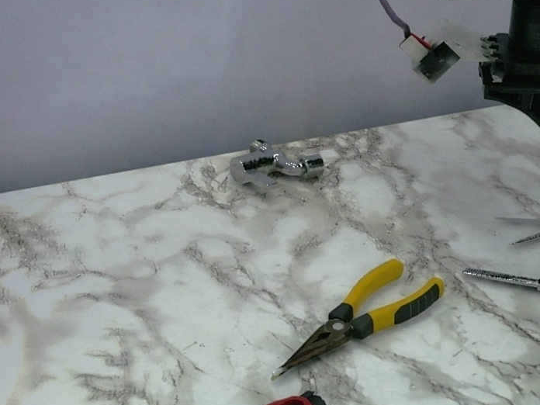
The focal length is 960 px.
Q: Seen from the camera, which is farther off, the spot at column 112, row 77 or the spot at column 1, row 275?
A: spot at column 112, row 77
Q: need distance the silver metal faucet at column 252, row 162 to the spot at column 31, row 263
Measure in mm. Leave out the unit.
A: 228
Q: distance from the spot at column 1, row 275 to the spot at column 458, row 140 in mm? Leave out the unit.
A: 483
Q: How far is the silver metal faucet at column 252, row 162 from where the picture was taken in mm? Leave out the unit.
A: 942
Q: Could you check which is nearer to the camera, the spot at column 50, row 258 or the spot at column 458, row 140?
A: spot at column 50, row 258
Q: What's the depth to the spot at column 449, row 9 in mm? Leave out the unit.
A: 1073
Q: Compute the depth of the spot at column 31, row 263 in camera coordinates. Measure in mm. Leave out the unit.
A: 849
Q: What's the distance to the spot at column 253, row 183 from the camera position in mm? Leave out the unit.
A: 956
